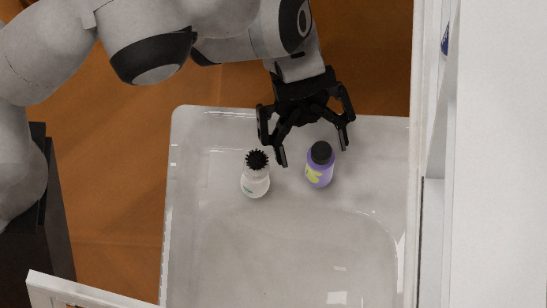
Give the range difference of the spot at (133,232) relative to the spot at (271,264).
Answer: The spot at (133,232) sits deeper in the scene than the spot at (271,264), by 0.72 metres.
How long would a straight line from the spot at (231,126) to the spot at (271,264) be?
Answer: As the crow flies, the spot at (231,126) to the spot at (271,264) is 0.22 metres.
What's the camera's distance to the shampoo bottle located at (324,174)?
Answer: The z-distance from the camera to the shampoo bottle located at (324,174) is 4.50 metres.
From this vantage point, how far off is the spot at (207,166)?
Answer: From the lens, the spot at (207,166) is about 4.57 metres away.
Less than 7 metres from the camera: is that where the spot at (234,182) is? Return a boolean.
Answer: true
